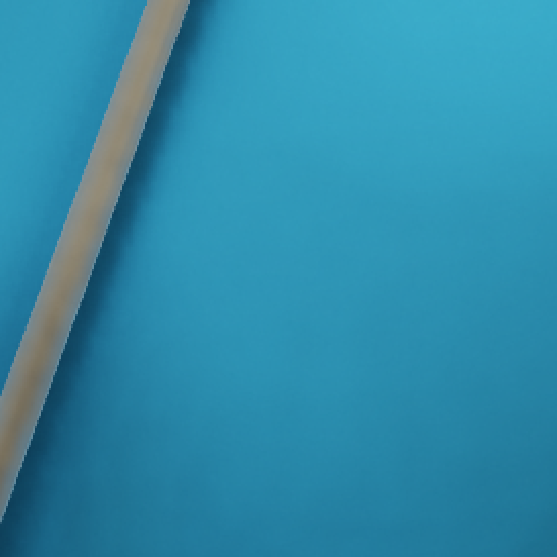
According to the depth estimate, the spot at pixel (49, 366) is 13.7 centimetres from the camera.
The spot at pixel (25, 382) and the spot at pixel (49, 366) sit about 0.3 centimetres from each other.
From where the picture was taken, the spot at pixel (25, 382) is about 13.6 centimetres away.
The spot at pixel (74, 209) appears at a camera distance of 14.1 centimetres.
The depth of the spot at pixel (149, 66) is 14.4 centimetres.
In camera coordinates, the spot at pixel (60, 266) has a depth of 13.9 centimetres.
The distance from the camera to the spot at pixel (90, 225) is 14.0 centimetres.
